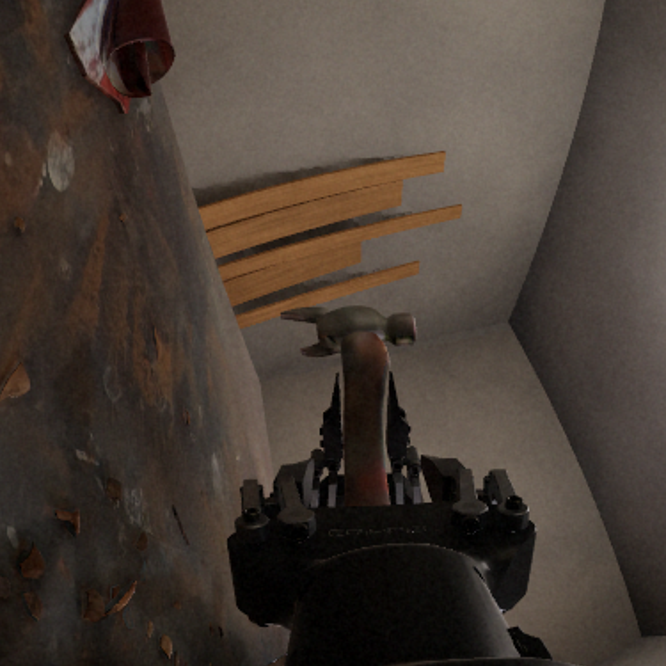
vertical gripper-frame offset to the rolled red brown sandpaper? Up 0.361 m.
How far do I shift left or right to line up with the rolled red brown sandpaper? Left 0.227 m.
With depth held fixed, what translation aligns the gripper with point column 201, row 537? Left 0.154 m / down 0.132 m.
I need to point straight at point column 84, row 276. How much left/right, how much up/down? Left 0.190 m / up 0.110 m.
